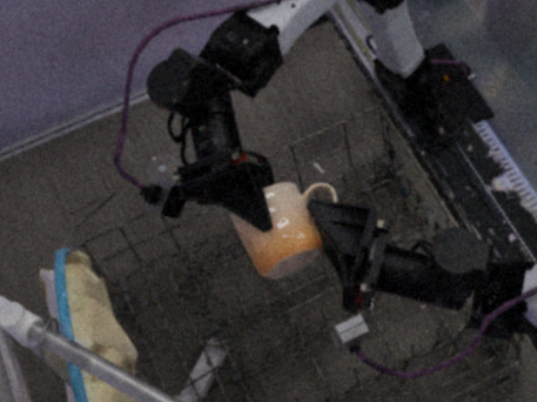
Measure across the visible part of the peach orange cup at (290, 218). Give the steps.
Physical span ≈ 11.1 cm
Endpoints: (273, 184), (312, 262)
Apparent span = √((312 − 273)² + (262 − 184)²) = 87 px
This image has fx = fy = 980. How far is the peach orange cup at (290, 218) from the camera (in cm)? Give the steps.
Depth = focal length × physical span ÷ apparent span = 980 × 11.1 ÷ 87 = 125.0 cm
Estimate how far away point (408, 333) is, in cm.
148.1
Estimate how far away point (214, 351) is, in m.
1.464
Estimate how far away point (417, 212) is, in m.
1.536
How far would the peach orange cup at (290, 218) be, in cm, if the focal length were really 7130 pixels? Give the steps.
Depth = focal length × physical span ÷ apparent span = 7130 × 11.1 ÷ 87 = 909.7 cm
